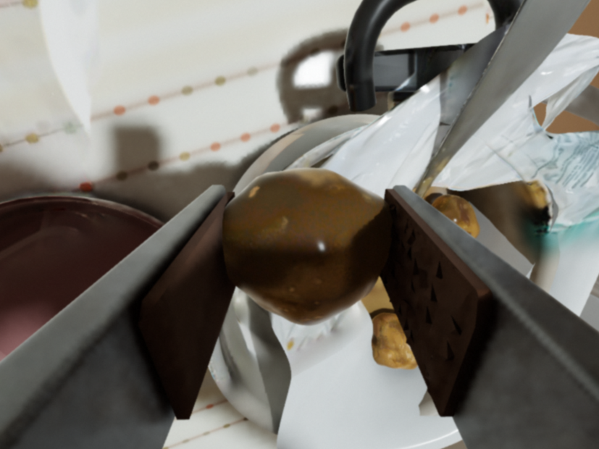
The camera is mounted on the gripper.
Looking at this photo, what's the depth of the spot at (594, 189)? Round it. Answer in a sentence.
Along the camera's viewing axis, the spot at (594, 189) is 6 inches out.

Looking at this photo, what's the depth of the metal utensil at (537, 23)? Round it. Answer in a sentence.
Along the camera's viewing axis, the metal utensil at (537, 23) is 3 inches out.

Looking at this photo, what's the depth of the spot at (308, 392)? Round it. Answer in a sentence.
Along the camera's viewing axis, the spot at (308, 392) is 7 inches out.

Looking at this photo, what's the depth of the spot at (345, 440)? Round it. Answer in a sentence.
Along the camera's viewing axis, the spot at (345, 440) is 7 inches out.

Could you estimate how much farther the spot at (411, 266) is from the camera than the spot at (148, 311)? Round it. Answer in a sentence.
Relative to the spot at (148, 311), the spot at (411, 266) is further back by 1 inch.

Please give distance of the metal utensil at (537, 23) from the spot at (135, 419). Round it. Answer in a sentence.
The vector from the metal utensil at (537, 23) to the spot at (135, 419) has a length of 5 inches.

